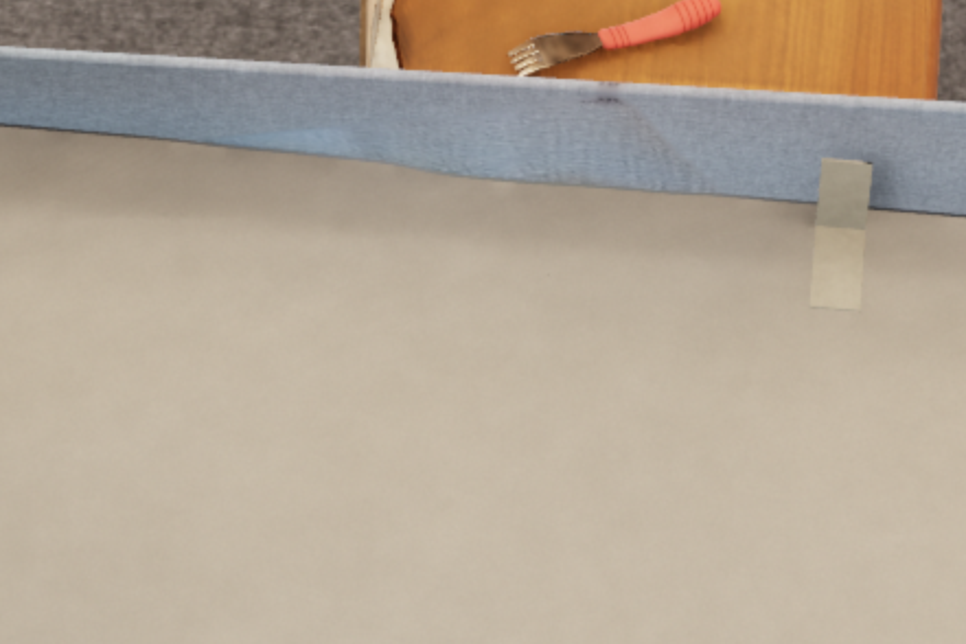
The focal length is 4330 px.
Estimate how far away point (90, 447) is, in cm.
245.5
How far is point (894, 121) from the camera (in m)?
2.527
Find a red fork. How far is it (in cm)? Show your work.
Pixel: (673, 25)
Edge pixels: (510, 61), (720, 5)
Size in pixels = sqrt((720 - 510)^2 + (61 - 5)^2) = 217 px
Physical size: about 13.7 cm
Distance from the camera = focal length * physical size / size in pixels = 4330 * 13.7 / 217 = 273.4 cm
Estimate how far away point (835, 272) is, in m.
2.558
